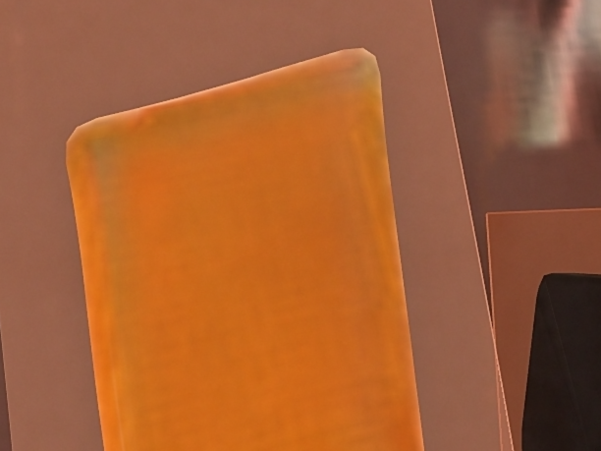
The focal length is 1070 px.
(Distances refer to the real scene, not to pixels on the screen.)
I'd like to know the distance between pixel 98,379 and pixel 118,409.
Around 0.5 centimetres.
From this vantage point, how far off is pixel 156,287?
Close to 12.1 centimetres.
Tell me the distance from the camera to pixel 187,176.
Somewhere near 12.6 centimetres.
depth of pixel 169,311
Around 12.0 centimetres.
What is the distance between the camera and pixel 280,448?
Approximately 11.7 centimetres.
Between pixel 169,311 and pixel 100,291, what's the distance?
0.8 centimetres or so.
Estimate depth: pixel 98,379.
It's about 11.9 centimetres away.
